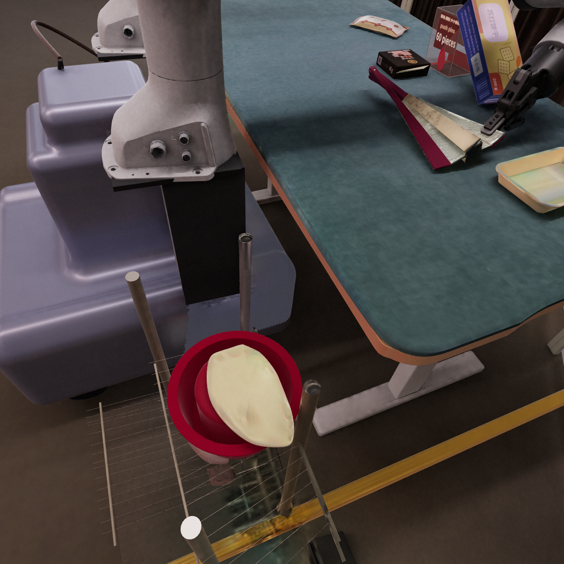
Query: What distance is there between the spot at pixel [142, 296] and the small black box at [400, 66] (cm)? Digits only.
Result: 76.3
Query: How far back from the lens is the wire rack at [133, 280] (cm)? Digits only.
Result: 67.8
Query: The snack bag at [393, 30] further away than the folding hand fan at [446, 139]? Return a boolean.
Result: True
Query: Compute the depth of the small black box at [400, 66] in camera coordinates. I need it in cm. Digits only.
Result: 92.9
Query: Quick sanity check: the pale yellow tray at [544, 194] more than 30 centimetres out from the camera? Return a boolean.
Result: True
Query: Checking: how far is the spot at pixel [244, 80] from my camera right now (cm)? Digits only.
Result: 90.0
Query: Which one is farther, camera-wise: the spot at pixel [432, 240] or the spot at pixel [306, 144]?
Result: spot at pixel [306, 144]
